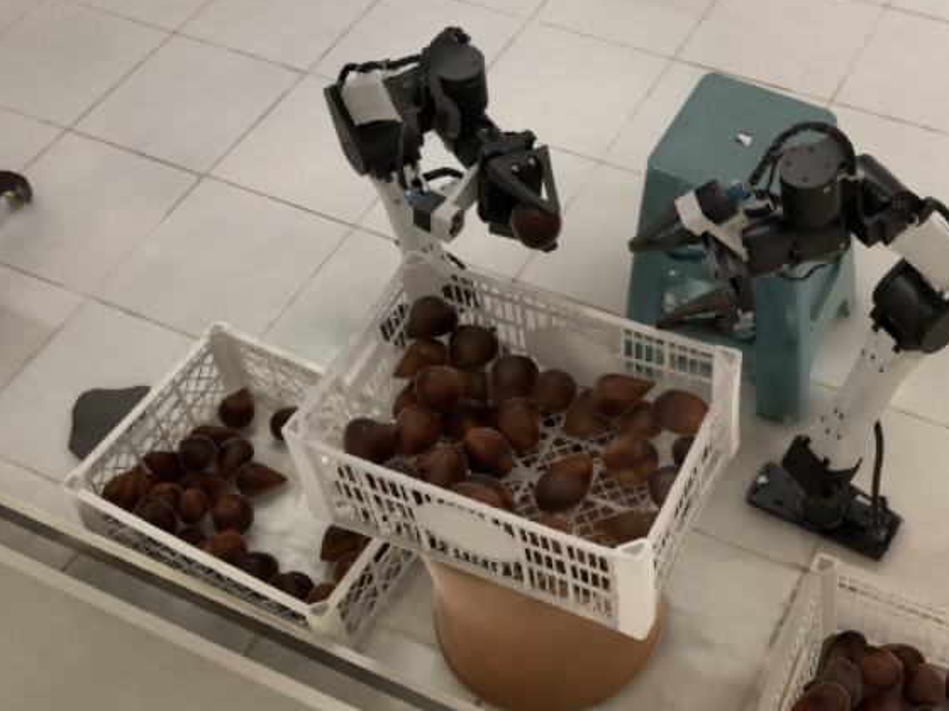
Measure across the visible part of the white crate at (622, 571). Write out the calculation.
Actual size: about 30.3 cm
Edges: (461, 568), (561, 299)
Apparent size = sqrt((561 - 461)^2 + (568 - 299)^2) = 287 px
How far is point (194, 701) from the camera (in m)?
1.665
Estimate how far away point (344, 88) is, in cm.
167.5
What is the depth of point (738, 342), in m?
1.841
